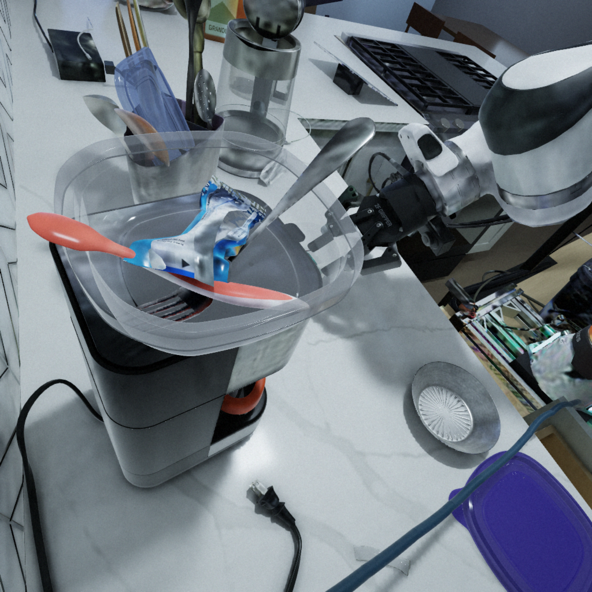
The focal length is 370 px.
Q: Tell me if the steel fork located at column 354, row 133 is farther away than the silver metal bowl located at column 449, row 412.
A: No
Q: What's nearer the camera in this picture, the snack wrapper located at column 178, row 257 or the checkered board located at column 344, row 81?
A: The snack wrapper
Q: Determine whether the red utensil located at column 91, row 240 or the dark blue cable located at column 383, row 559 is closer to the camera.
A: The red utensil
Q: Is it more than 30 inches from the camera to the surface at column 471, row 67?
A: Yes
Q: If you measured from the camera, would the surface at column 526, row 363 or the surface at column 2, row 174 be closer?
A: The surface at column 2, row 174
Q: In the actual world, the red utensil located at column 91, row 240 is how far from the silver metal bowl located at column 449, row 412? Roughly is fine. Say it as you would aloud.
A: Twenty-one inches
Q: Need depth of the surface at column 552, row 91 from the camera. Roughly is fine. Say it as you would aloud.
A: Thirteen inches
Q: Let me know the depth of the surface at column 545, row 261. Roughly is fine. Say it as you would aloud.
A: Forty-eight inches
